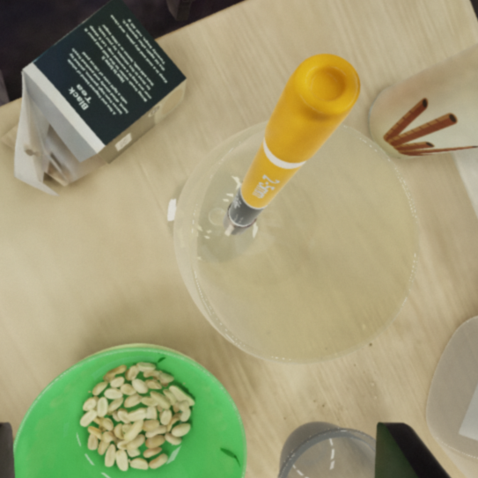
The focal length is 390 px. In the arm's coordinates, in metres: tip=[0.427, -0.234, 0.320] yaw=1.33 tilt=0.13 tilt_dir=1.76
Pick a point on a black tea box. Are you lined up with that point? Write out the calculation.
Black tea box: at (94, 111)
Spot straight below the gripper: (168, 273)
Offset right in the image: about -0.050 m
Offset up in the image: about 0.119 m
Image right, in the arm's axes = (cos(yaw), sin(yaw)) = (cos(1.33), sin(1.33)) = (0.238, 0.971)
Image up, in the arm's axes = (-sin(yaw), cos(yaw)) = (-0.971, 0.238)
Move = offset right * image right + offset up * image up = -0.050 * (0.238, 0.971) + 0.119 * (-0.971, 0.238) = (-0.127, -0.020) m
Goal = tip + move = (0.427, -0.234) + (-0.127, -0.020) = (0.300, -0.254) m
Length of the move = sqrt((-0.127)^2 + (-0.020)^2) = 0.129 m
Lined up (within 0.02 m)? 0.129 >= 0.02, so no
